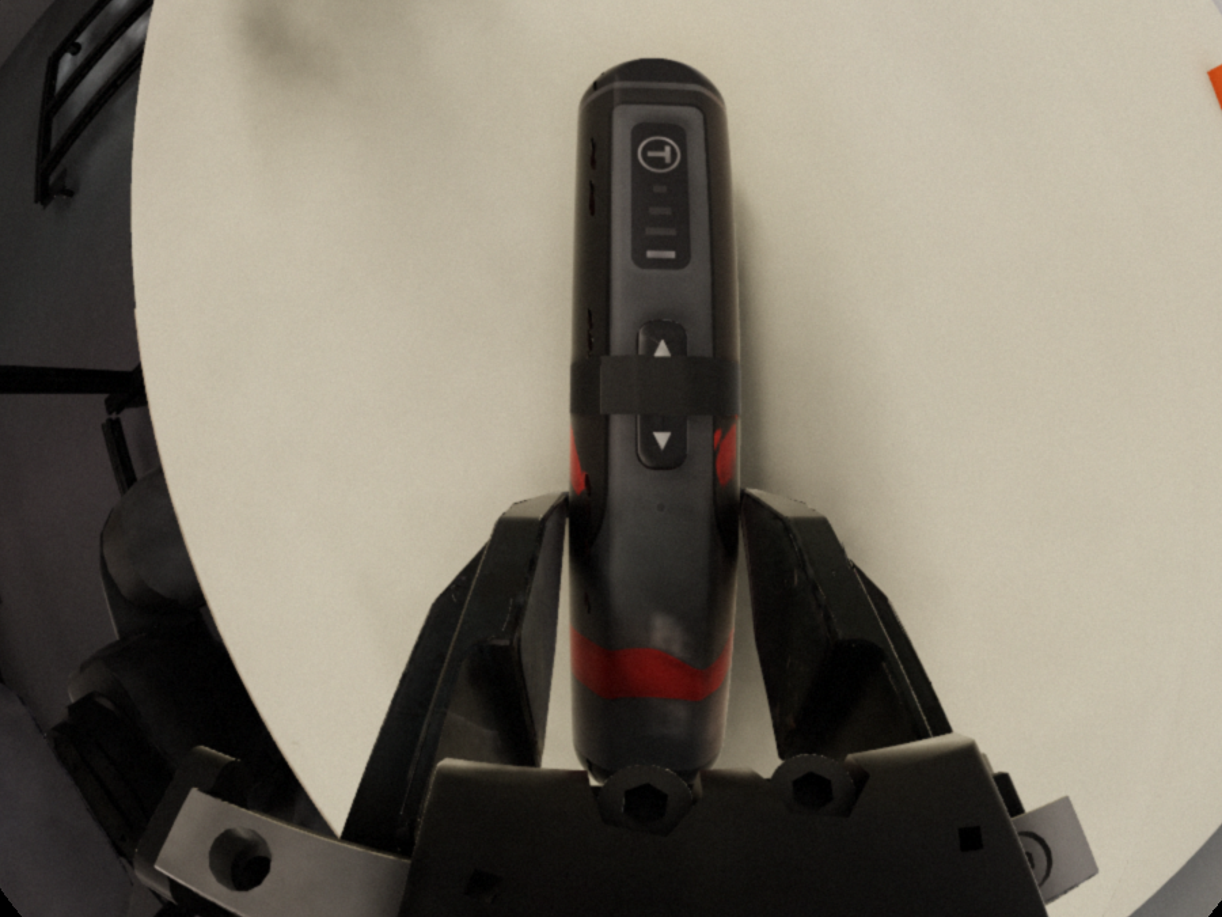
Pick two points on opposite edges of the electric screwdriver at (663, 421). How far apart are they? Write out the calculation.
Actual size ≈ 3.1 cm
Opposite edges: (570, 421), (739, 421)
Size in pixels = 739 − 570 = 169 px
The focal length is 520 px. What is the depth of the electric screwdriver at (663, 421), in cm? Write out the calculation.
Distance = focal length × actual size / size in pixels = 520 × 3.1 / 169 = 9.5 cm
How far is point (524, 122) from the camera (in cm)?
12.9
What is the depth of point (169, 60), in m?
0.128
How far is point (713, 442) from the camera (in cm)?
8.8
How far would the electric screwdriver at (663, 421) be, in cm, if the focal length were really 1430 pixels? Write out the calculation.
Distance = focal length × actual size / size in pixels = 1430 × 3.1 / 169 = 26.2 cm
